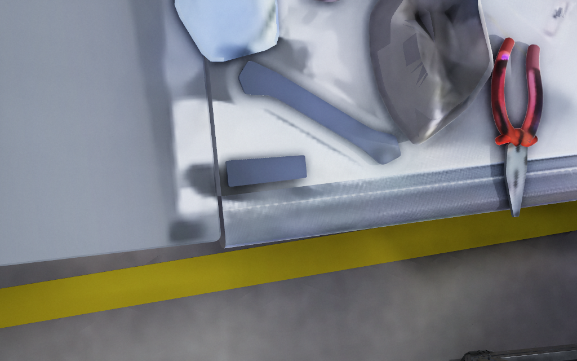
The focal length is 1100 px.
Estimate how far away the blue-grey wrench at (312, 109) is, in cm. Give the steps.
True size ≈ 20.4 cm
Edges: (240, 72), (400, 155)
Apparent size = √((400 − 240)² + (155 − 72)²) = 180 px
Depth = focal length × true size ÷ apparent size = 1100 × 20.4 ÷ 180 = 124.7 cm
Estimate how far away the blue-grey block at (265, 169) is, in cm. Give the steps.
True size ≈ 8.9 cm
Edges: (226, 173), (305, 166)
Apparent size = √((305 − 226)² + (173 − 166)²) = 79 px
Depth = focal length × true size ÷ apparent size = 1100 × 8.9 ÷ 79 = 123.9 cm
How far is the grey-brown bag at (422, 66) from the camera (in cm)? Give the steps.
True size ≈ 13.2 cm
Edges: (375, 78), (491, 51)
Apparent size = √((491 − 375)² + (78 − 51)²) = 119 px
Depth = focal length × true size ÷ apparent size = 1100 × 13.2 ÷ 119 = 122.0 cm
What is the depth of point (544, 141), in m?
1.291
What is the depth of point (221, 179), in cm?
119.7
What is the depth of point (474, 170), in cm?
127.0
